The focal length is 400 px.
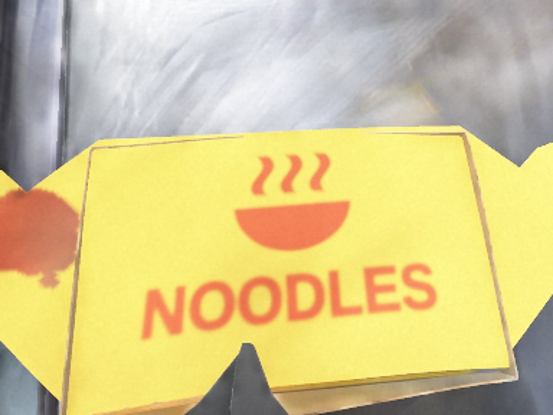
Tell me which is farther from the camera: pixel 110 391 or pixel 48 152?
pixel 48 152

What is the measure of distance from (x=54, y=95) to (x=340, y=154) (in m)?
0.184

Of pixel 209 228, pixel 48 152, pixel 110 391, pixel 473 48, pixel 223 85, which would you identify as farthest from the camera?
pixel 473 48

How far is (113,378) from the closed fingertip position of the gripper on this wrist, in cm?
6.6

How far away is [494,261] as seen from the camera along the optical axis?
176mm

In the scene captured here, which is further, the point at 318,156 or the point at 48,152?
the point at 48,152

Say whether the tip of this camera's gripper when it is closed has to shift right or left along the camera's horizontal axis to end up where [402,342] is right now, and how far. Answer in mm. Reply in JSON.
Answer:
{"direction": "right", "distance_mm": 59}

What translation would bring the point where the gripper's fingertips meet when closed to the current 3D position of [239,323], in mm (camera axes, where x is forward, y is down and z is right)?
(46, 1, -6)

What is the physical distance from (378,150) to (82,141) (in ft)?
0.568

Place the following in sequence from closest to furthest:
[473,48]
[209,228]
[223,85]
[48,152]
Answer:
[209,228]
[48,152]
[223,85]
[473,48]

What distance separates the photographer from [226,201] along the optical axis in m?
0.177

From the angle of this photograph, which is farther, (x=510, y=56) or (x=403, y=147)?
(x=510, y=56)

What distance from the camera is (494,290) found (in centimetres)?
17.4

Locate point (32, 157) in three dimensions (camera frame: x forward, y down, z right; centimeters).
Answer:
(23.6, -2.9, -14.3)

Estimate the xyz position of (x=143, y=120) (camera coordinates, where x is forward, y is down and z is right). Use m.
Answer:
(0.250, -0.054, -0.083)

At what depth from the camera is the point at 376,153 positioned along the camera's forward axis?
0.190m

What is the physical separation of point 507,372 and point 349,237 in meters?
0.085

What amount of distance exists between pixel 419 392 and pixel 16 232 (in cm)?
17.6

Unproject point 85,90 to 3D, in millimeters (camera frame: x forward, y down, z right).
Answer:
(252, -74, -120)

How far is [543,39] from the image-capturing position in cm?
29.9

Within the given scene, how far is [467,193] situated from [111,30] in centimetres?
24.1

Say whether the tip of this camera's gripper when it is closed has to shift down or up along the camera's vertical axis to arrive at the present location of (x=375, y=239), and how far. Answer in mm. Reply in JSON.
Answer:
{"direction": "up", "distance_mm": 31}

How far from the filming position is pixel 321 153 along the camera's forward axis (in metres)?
0.187

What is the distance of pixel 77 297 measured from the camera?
161mm

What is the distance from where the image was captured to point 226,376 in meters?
0.093

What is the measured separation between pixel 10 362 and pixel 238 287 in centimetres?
13.2

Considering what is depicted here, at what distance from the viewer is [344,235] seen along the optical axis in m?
0.175
